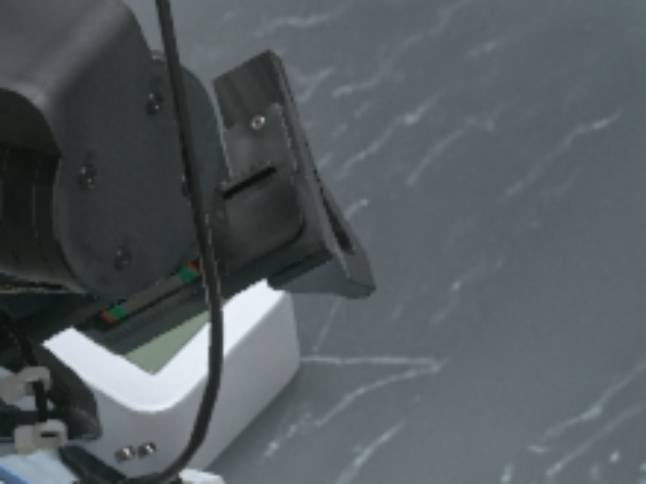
Could you estimate how far pixel (x=233, y=479) is from the camera? Report lengths in centimeters. Round it. Say it as you would aloud.
One hundred twenty-three centimetres.
How far does pixel (x=283, y=418) lie from the point of view of this shot? Report lengths in centimeters. Round it. Say it as you would aloud.
One hundred twenty-five centimetres.
camera-to-pixel (x=538, y=294) minus camera-to-pixel (x=113, y=195)? Report lengths in centimeters. Round it. Say it as you would aloud.
Thirty-seven centimetres.
How far are pixel (x=538, y=294) and pixel (x=233, y=479) from each other? Report lengths in centimeters. Round it. Say it as you would aloud.
Twelve centimetres.
What depth does the camera see pixel (x=550, y=30) at? Report lengths in centimeters. Round it. Say it as you would aloud.
One hundred thirty-four centimetres.
